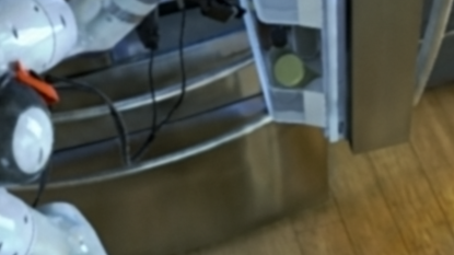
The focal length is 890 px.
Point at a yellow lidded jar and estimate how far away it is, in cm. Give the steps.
Location: (287, 65)
Endpoints: (277, 61), (308, 83)
Apparent span = √((308 - 277)² + (83 - 61)²) = 38 px
Physical span ≈ 6.6 cm
Depth = focal length · physical span / apparent span = 890 · 6.6 / 38 = 154.6 cm
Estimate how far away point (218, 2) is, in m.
1.492
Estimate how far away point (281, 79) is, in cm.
147.7
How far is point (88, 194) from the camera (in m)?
2.088
